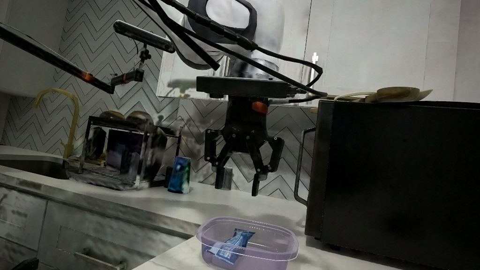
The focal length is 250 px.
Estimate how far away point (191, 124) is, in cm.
137.4
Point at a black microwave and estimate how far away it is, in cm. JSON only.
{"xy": [389, 193], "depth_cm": 50.1}
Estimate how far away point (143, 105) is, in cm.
149.3
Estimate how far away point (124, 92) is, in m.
1.551
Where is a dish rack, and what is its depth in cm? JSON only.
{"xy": [132, 177], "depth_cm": 93.1}
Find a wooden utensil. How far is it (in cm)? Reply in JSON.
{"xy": [378, 96], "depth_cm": 50.9}
